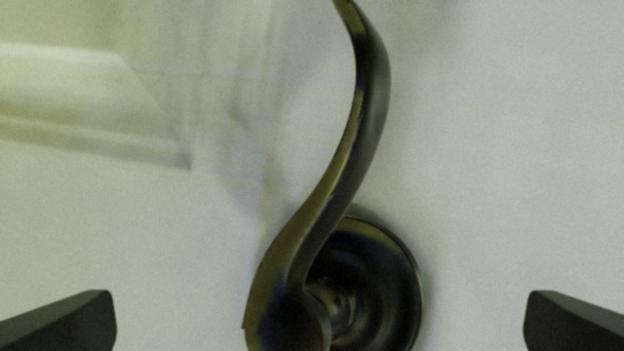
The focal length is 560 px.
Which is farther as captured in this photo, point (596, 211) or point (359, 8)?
point (596, 211)

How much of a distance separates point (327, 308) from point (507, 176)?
76 millimetres

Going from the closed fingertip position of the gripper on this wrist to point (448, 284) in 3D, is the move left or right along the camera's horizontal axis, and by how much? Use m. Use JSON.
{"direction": "right", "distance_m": 0.047}

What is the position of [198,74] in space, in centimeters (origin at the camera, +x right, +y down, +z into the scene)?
(-4.9, -4.3, 23.8)

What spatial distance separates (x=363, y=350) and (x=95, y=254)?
5.14 inches

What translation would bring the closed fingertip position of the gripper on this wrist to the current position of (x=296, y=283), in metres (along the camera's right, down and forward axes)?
(-0.006, 0.007, 0.058)

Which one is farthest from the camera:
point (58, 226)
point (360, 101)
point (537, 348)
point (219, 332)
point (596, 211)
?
point (58, 226)

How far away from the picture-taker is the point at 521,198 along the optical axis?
189 millimetres

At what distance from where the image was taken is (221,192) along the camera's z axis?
229 millimetres

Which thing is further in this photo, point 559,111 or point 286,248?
point 559,111

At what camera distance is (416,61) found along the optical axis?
202 mm

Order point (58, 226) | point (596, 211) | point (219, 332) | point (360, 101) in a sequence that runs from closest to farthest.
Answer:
point (360, 101) → point (596, 211) → point (219, 332) → point (58, 226)

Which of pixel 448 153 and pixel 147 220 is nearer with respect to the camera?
pixel 448 153

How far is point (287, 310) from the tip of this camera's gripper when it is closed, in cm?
5.7

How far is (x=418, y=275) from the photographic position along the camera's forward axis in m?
0.196

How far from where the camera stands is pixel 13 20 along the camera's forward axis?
27.0 cm

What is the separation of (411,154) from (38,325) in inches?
5.77

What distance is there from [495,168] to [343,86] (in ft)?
0.208

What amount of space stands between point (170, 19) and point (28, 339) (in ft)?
0.650

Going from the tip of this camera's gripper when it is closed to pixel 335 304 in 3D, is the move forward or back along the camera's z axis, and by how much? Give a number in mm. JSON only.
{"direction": "forward", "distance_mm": 77}

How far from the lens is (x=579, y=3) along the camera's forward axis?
0.184m

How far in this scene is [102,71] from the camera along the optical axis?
0.842 feet

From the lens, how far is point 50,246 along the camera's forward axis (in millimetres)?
259

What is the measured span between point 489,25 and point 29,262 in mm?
228

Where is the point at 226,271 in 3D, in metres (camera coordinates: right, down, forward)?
(-0.035, 0.039, 0.227)

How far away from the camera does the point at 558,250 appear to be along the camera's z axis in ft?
0.605

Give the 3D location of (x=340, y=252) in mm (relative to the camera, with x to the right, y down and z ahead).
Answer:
(10, 28, 200)
